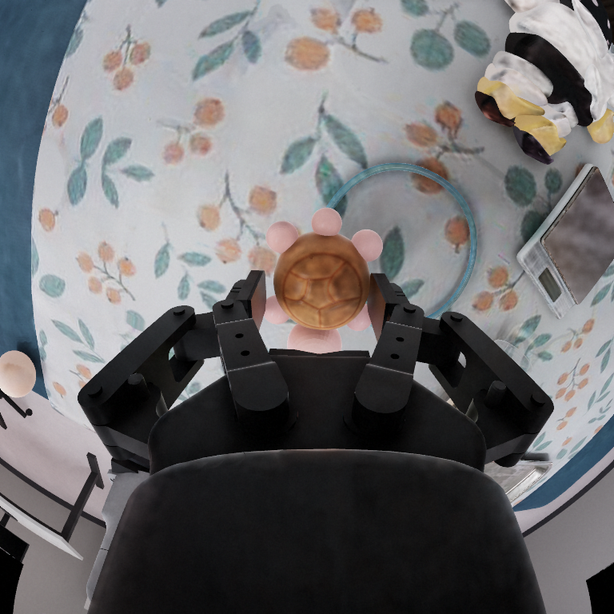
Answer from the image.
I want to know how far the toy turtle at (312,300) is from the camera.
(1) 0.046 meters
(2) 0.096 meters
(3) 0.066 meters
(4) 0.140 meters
(4) 0.140 meters
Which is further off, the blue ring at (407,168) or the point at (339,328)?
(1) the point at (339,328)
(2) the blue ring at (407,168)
(1) the point at (339,328)
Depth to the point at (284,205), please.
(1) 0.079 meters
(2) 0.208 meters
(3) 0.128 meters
(2) 0.208 meters
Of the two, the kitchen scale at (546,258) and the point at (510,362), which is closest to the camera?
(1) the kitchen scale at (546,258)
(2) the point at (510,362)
(2) the point at (510,362)
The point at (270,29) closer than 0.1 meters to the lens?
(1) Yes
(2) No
(2) No
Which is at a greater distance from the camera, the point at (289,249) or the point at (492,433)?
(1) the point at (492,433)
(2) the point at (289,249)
(2) the point at (289,249)
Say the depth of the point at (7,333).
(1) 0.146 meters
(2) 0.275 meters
(2) 0.275 meters
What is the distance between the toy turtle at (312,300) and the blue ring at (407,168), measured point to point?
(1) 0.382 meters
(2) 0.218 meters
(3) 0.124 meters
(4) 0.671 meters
(3) 0.124 meters
